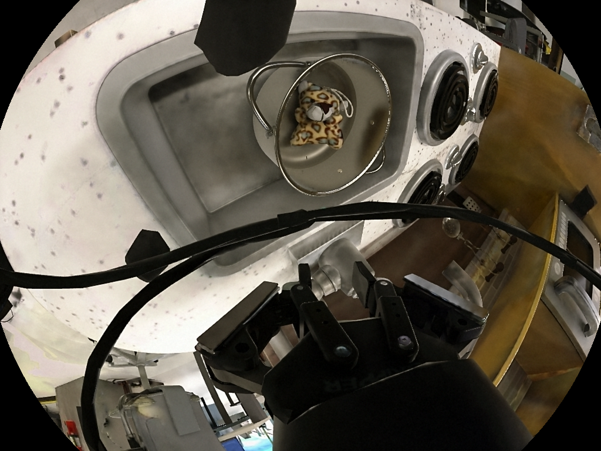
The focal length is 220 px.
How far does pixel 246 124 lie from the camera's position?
7.00 inches

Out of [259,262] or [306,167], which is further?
[306,167]

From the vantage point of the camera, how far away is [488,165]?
0.378 m

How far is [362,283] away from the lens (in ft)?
0.472

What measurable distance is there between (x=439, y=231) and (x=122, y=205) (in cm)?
49.9

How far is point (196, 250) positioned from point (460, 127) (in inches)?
16.28

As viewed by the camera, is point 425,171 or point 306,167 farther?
point 425,171

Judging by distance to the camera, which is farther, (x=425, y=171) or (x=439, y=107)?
(x=425, y=171)

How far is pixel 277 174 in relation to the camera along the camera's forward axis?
0.775 ft

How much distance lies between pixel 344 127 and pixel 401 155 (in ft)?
0.242

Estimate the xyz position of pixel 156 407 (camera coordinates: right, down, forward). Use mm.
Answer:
(-692, 876, 612)

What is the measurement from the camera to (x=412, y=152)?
0.771 ft

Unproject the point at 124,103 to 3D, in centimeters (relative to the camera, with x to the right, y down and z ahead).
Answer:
(-8.6, -6.0, 7.0)

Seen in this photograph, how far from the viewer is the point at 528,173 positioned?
282mm

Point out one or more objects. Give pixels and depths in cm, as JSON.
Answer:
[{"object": "hanging ladle", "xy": [457, 225], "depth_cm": 33.1}, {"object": "small plush leopard", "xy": [319, 100], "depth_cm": 16.7}]

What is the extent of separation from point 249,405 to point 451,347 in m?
1.624

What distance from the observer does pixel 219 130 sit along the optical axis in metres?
0.167

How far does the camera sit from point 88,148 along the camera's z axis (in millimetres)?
68
